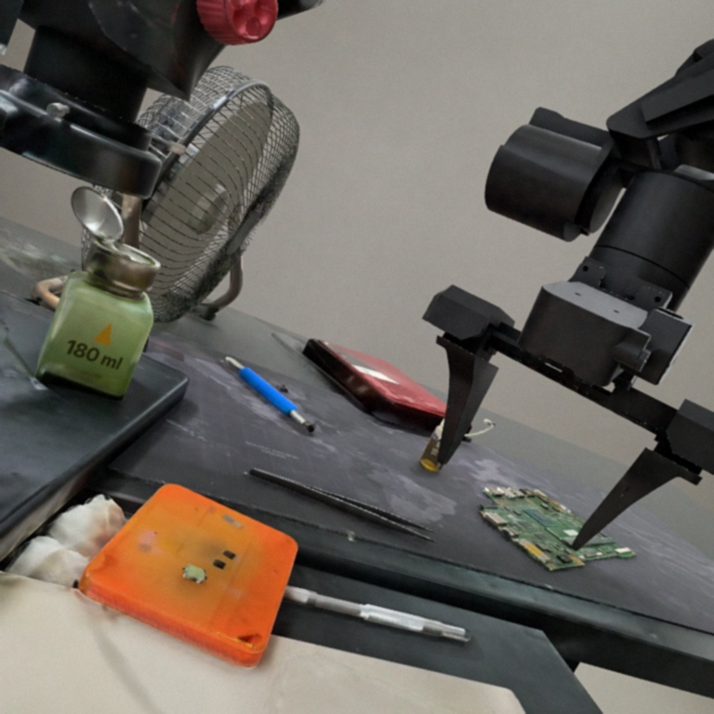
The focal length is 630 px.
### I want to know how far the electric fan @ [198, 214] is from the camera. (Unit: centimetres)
59.7

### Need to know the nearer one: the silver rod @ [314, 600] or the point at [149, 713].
point at [149, 713]

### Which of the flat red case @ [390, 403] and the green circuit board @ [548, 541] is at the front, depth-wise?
green circuit board

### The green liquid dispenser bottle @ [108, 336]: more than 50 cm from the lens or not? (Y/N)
N

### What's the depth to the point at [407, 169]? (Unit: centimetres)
152.3

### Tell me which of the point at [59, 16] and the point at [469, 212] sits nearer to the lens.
point at [59, 16]

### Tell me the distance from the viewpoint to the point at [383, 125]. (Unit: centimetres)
148.3

